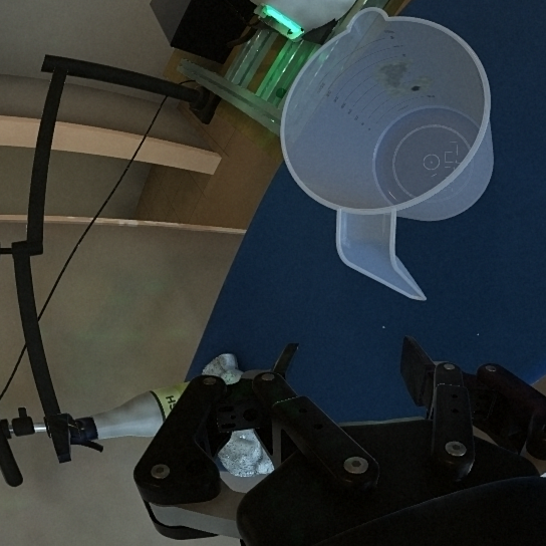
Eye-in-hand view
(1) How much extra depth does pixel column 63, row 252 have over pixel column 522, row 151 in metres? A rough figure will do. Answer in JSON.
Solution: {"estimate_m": 0.58}
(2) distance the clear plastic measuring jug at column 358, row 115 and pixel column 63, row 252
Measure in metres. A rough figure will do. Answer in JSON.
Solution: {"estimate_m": 0.84}
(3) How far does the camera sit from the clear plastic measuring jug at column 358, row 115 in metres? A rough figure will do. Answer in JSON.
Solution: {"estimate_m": 0.24}
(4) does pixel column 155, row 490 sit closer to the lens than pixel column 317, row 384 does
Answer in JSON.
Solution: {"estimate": true}
